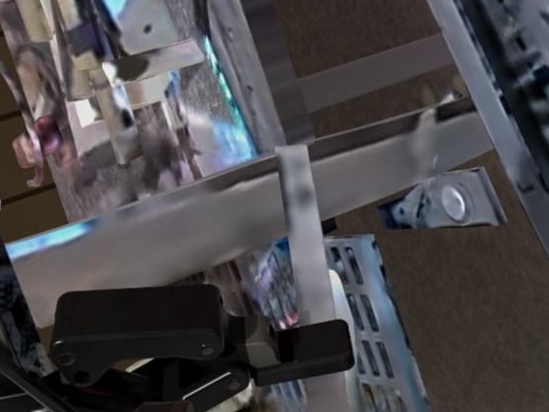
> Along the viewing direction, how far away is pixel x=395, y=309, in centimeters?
70.3 cm
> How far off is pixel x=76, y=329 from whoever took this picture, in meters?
0.368 m
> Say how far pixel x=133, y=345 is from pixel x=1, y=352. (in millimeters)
60 mm
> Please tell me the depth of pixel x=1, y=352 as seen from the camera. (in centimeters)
39.8 cm
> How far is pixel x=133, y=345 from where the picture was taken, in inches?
14.5 in
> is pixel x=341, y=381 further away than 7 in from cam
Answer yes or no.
yes
